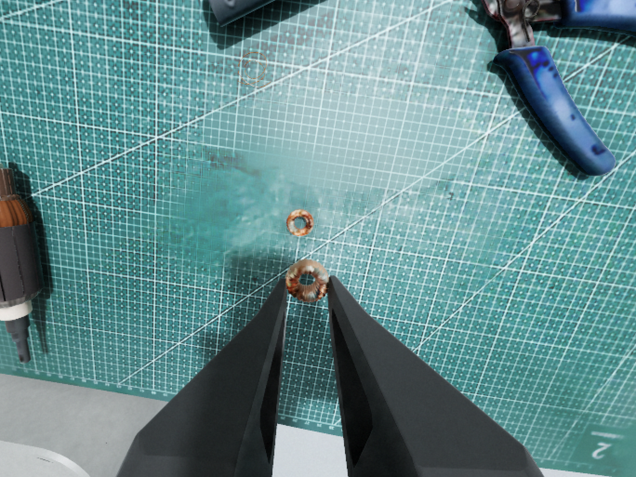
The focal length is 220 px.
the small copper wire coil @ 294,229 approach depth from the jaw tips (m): 0.040
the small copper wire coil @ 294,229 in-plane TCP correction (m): left: 0.008, up: 0.009
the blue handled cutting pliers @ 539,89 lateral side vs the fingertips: right
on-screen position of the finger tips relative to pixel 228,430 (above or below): above
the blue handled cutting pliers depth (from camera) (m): 0.114
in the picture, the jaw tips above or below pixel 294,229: below
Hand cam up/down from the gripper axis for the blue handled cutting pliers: up
